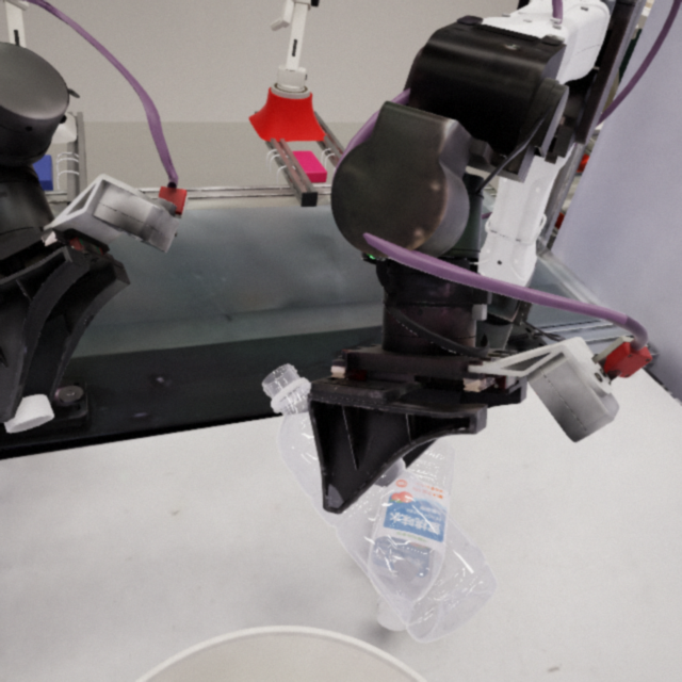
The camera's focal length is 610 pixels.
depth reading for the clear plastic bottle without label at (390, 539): 37 cm.
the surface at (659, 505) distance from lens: 70 cm.
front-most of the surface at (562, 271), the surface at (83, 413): The surface at (83, 413).
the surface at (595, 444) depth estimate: 76 cm.
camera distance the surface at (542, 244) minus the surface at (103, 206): 74 cm.
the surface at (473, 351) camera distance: 33 cm.
